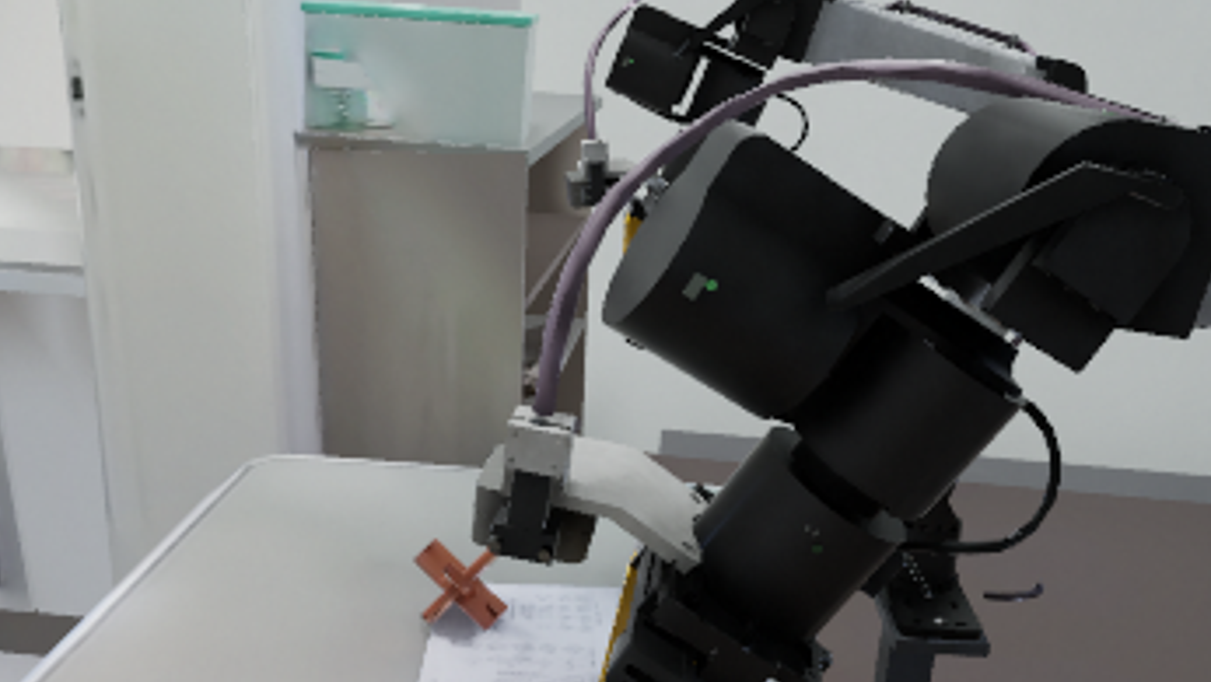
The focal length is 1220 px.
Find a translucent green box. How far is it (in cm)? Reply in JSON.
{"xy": [379, 57], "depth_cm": 161.6}
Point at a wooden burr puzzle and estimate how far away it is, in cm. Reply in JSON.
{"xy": [432, 557], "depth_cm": 105.3}
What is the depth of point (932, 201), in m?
0.392
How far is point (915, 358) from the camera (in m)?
0.359
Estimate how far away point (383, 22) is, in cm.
160.3
